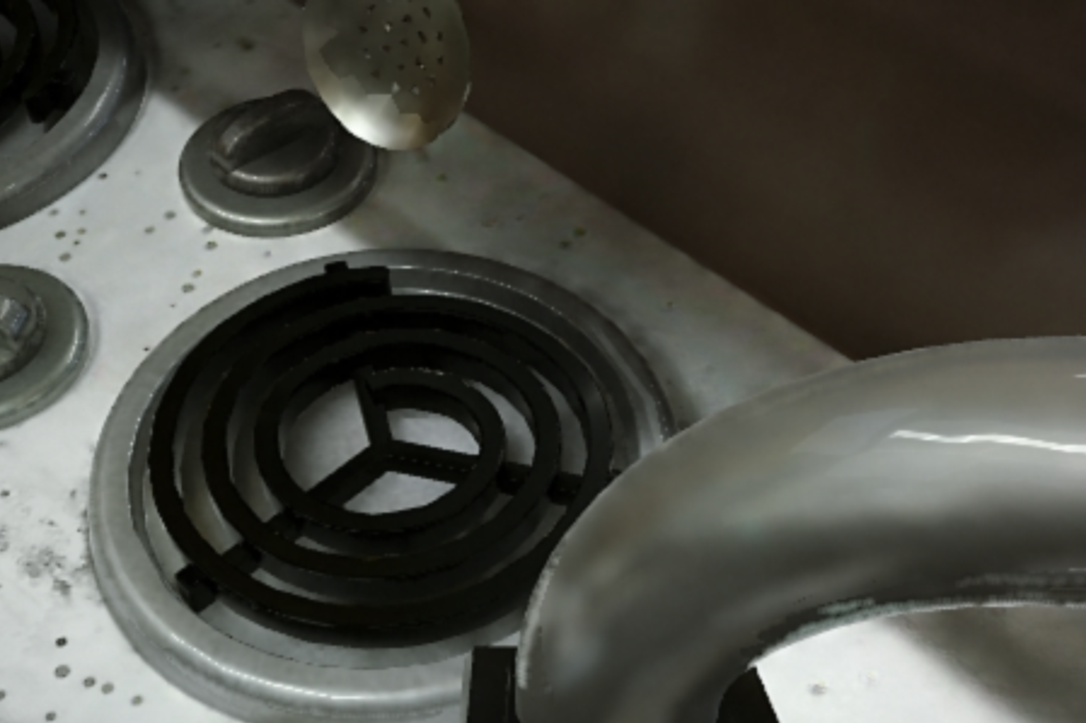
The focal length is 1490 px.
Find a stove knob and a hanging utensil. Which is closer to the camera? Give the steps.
Stove knob: at (274, 141), depth ≈ 39.2 cm
Hanging utensil: at (376, 100), depth ≈ 33.0 cm
Depths: 33.0 < 39.2
Answer: hanging utensil
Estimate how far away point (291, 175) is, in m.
0.388
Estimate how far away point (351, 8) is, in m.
0.323
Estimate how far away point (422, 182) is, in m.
0.402
